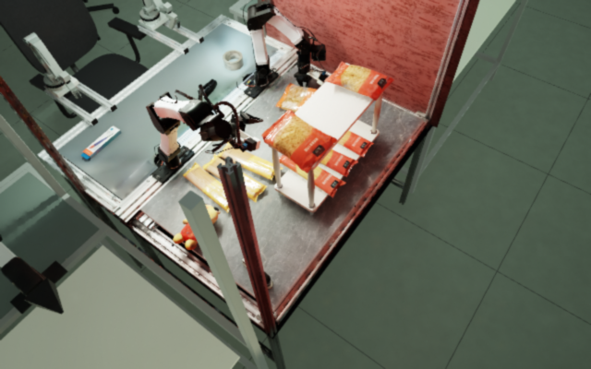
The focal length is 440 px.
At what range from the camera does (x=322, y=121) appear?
159.3 cm

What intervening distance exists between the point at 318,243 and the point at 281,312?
29.5cm

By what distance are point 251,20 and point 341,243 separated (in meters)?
0.99

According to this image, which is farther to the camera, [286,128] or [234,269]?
[234,269]

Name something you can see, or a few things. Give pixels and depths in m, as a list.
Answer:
- yellow spaghetti bag (204,183): 1.856 m
- red pasta bag (300,144): 1.499 m
- red spaghetti bag (327,181): 1.758 m
- tape roll (231,53): 2.287 m

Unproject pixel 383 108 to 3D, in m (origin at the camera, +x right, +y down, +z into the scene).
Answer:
(0.414, -0.358, 2.090)

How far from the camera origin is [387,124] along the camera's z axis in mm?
2035

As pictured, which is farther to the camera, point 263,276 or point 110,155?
point 110,155

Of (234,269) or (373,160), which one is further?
(373,160)

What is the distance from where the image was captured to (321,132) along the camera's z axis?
152.5 cm

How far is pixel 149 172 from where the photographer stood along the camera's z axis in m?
1.92

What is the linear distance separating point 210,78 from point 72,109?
666mm

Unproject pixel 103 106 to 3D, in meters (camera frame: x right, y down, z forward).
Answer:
(-0.928, -0.378, 2.154)

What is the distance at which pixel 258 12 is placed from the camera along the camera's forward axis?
184.6 cm

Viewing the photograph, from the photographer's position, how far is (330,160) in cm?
181.2

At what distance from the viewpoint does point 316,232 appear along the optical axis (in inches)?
68.29

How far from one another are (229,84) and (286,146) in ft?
2.80

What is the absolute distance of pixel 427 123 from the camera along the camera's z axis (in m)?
2.06
